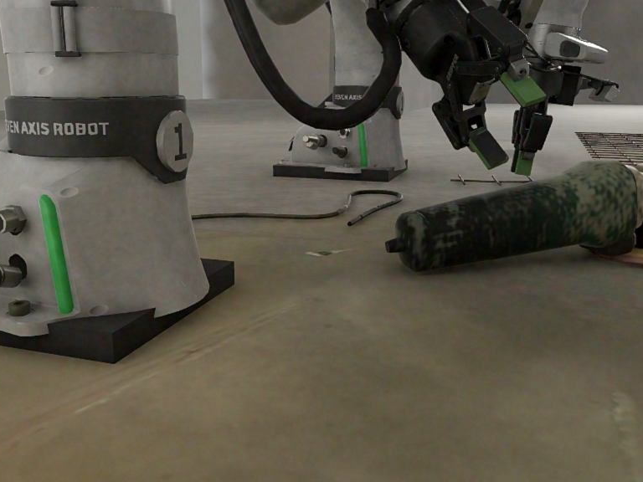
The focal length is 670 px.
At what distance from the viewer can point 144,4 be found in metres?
0.41

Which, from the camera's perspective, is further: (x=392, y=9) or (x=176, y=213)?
(x=392, y=9)

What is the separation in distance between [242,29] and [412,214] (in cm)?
25.8

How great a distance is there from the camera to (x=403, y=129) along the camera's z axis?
2.29 metres

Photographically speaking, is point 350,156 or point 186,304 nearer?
point 186,304

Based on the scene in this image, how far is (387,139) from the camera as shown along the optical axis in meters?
1.14

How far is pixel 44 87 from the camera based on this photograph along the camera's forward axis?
1.319 feet

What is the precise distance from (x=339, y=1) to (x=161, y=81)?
701 mm

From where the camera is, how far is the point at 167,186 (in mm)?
444

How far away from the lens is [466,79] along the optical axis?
0.68 meters

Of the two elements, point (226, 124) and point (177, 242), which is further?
point (226, 124)

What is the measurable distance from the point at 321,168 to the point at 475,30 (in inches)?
20.91

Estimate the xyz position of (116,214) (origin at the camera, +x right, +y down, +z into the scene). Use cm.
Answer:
(-12.9, -1.7, 42.0)

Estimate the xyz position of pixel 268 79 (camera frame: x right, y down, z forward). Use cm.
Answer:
(-5.3, -16.2, 67.1)

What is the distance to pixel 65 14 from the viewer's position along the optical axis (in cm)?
38.5

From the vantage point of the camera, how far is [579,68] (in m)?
1.04

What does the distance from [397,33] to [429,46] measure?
56 millimetres
